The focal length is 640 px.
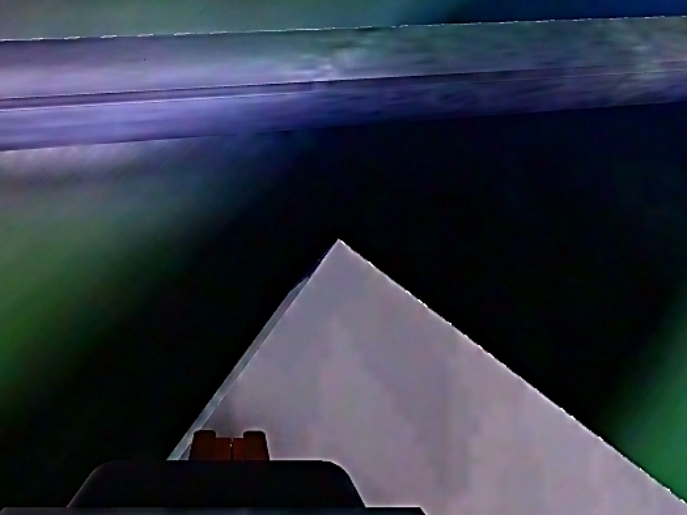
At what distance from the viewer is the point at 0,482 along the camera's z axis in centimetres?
15.3

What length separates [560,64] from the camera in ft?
0.78

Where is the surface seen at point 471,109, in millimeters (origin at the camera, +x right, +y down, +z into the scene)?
(40, -50, 244)

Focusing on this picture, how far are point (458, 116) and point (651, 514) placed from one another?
0.14 metres

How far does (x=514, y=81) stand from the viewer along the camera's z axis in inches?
9.17

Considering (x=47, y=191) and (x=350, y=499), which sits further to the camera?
(x=47, y=191)

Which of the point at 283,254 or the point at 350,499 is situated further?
the point at 283,254

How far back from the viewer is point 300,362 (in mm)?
150

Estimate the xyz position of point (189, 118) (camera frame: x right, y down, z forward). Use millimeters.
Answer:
(-50, -41, 196)

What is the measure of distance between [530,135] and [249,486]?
0.23 meters

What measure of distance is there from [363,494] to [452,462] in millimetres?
24

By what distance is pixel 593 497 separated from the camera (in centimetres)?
16.5

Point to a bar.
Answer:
(223, 83)

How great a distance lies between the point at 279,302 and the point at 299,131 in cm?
6.1

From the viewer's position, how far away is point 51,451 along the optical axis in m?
0.16

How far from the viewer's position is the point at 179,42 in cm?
19.0

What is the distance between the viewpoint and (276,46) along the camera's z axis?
20.1cm
